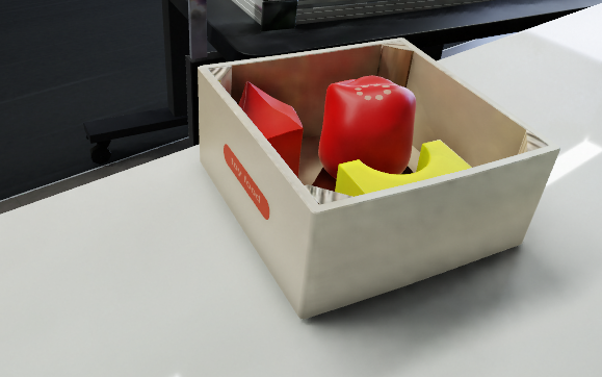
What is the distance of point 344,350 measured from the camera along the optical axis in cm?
25.8

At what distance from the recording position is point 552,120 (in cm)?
43.3

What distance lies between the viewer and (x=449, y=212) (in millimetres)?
270

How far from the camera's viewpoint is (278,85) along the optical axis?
0.347m

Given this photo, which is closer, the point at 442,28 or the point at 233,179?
the point at 233,179

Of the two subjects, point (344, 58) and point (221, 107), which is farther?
point (344, 58)

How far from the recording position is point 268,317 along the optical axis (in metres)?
0.269

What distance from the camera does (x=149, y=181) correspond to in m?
0.340

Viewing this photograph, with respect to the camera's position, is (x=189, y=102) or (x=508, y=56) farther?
(x=189, y=102)

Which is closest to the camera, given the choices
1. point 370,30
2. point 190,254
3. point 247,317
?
point 247,317

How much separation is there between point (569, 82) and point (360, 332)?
325mm

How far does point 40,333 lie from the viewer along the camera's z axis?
25.3cm

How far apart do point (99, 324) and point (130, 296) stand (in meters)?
0.019

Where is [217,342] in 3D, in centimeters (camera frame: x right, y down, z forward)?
(-3.5, 6.4, 25.6)

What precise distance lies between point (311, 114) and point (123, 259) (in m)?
0.145

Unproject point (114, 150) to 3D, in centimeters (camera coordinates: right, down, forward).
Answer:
(-56.5, -11.5, 185.5)

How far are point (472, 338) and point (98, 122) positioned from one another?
1638 mm

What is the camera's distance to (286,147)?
318 mm

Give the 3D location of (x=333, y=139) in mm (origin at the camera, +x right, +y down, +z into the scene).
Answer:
(17, -25, 312)

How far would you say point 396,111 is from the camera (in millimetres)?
303

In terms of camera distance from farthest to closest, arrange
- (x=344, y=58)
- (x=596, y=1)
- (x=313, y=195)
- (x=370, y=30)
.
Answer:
(x=596, y=1), (x=370, y=30), (x=344, y=58), (x=313, y=195)

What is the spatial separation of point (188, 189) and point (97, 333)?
0.343 ft

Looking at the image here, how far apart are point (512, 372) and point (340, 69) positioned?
0.193 meters
